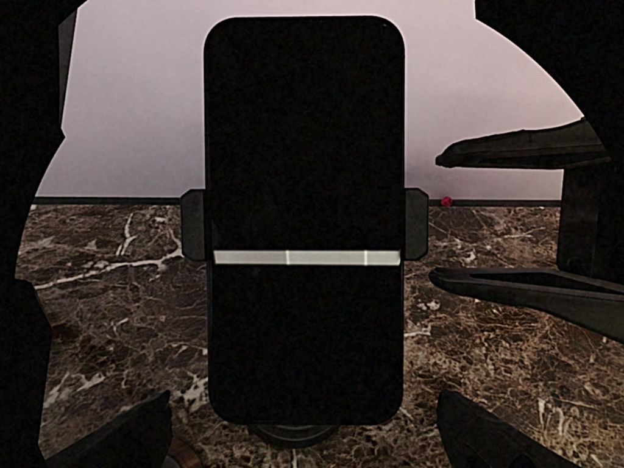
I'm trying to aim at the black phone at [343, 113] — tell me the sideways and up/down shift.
1.3cm to the right, then 9.4cm up

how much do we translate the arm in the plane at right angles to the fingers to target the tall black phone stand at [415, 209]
3.7cm to the right, then 6.2cm up

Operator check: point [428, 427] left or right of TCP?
Right

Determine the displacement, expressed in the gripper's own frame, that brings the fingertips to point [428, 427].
10.4cm to the right, then 15.1cm down, then 13.0cm forward

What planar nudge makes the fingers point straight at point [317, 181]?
0.3cm to the right, then 7.1cm up

